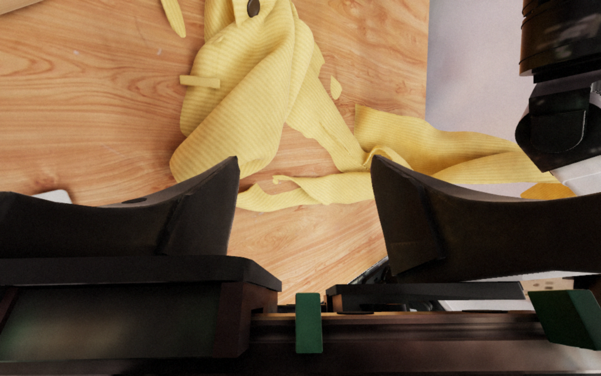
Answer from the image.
- Is the spot at (145, 235) at less than 4.4 cm from the camera?
- no
- Is the spot at (33, 191) at less than 44 cm from the camera?
- yes
- Is the spot at (542, 121) at less than 40 cm from the camera?
- yes
- Is the spot at (76, 191) at less than 46 cm from the camera?
- yes
- Is the spot at (416, 0) at less than 80 cm from the camera?
- yes
